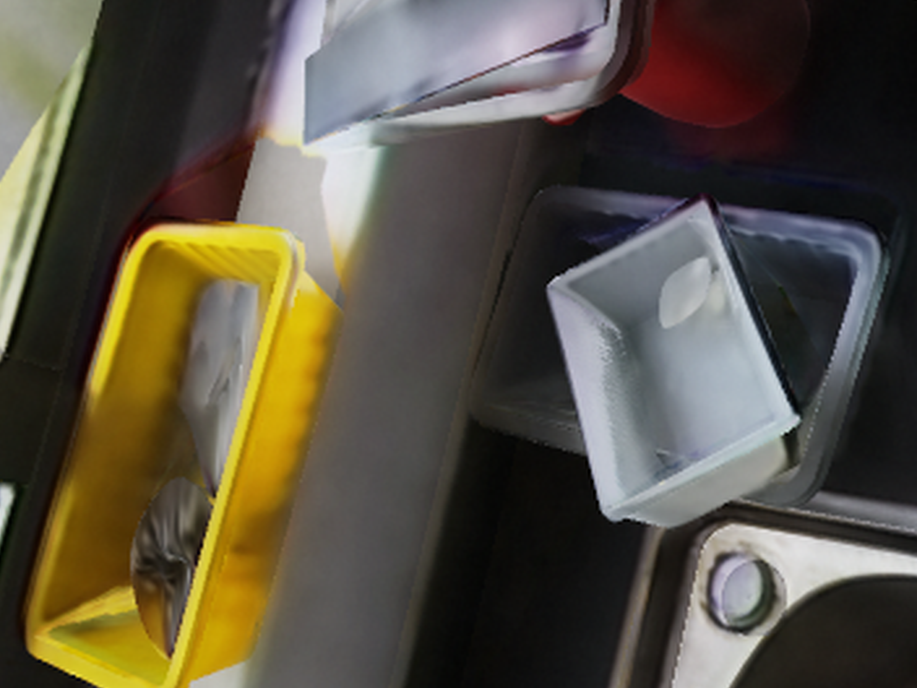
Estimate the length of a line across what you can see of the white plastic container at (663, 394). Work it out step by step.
Real size ≈ 9.6 cm
Edges: (575, 407), (768, 328)
Apparent size = √((768 − 575)² + (407 − 328)²) = 209 px
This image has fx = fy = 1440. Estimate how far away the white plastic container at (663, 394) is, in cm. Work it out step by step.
Distance = focal length × real size ÷ apparent size = 1440 × 9.6 ÷ 209 = 66.1 cm
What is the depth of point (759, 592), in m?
0.689
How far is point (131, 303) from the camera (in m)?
0.700
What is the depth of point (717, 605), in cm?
70.3
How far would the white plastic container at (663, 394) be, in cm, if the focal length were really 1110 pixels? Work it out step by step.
Distance = focal length × real size ÷ apparent size = 1110 × 9.6 ÷ 209 = 51.0 cm
